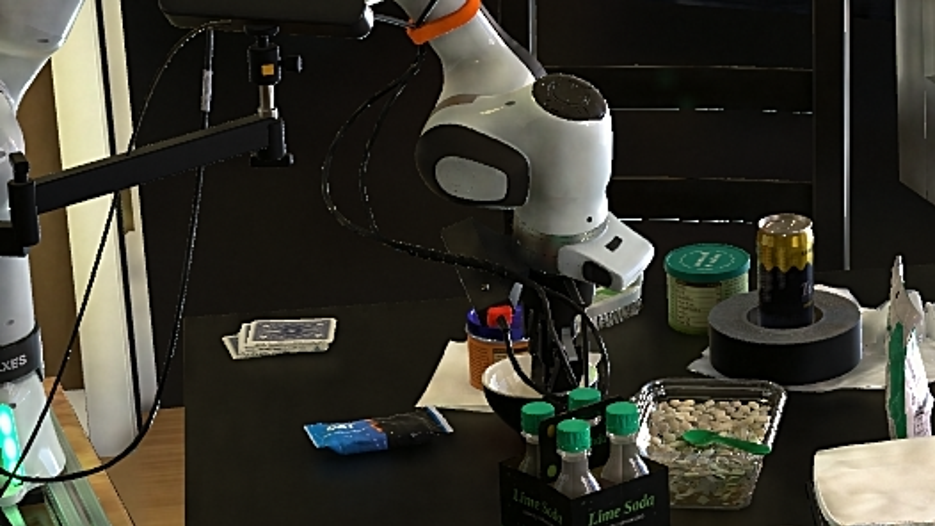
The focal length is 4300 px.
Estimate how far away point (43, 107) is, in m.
5.984
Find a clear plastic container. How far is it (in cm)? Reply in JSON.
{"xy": [706, 482], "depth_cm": 404.6}
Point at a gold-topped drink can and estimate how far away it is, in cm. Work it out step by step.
Position in the image: (775, 278)
Edges: (757, 271), (813, 271)
Apparent size = 813 − 757 = 56 px
True size ≈ 5.7 cm
Distance from the camera = focal length × true size / apparent size = 4300 × 5.7 / 56 = 437.7 cm
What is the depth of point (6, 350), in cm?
391.6
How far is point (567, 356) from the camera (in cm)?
406.3
